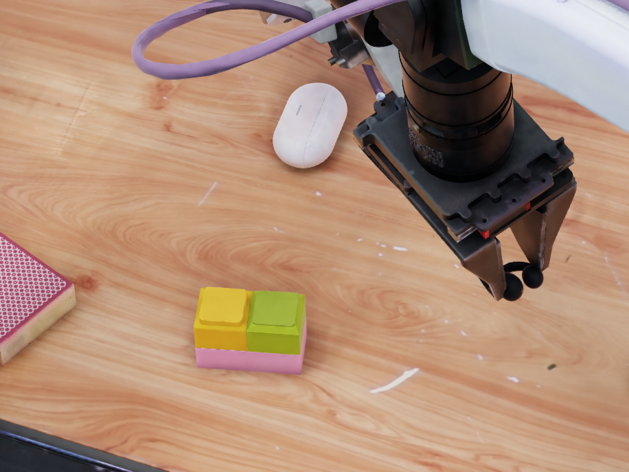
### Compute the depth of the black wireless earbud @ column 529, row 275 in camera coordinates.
In camera coordinates, the black wireless earbud @ column 529, row 275 has a depth of 5.2 feet.

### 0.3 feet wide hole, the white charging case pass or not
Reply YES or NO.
YES

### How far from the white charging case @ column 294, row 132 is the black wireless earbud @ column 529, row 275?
A straight line from the black wireless earbud @ column 529, row 275 to the white charging case @ column 294, row 132 would be 0.9 feet long.

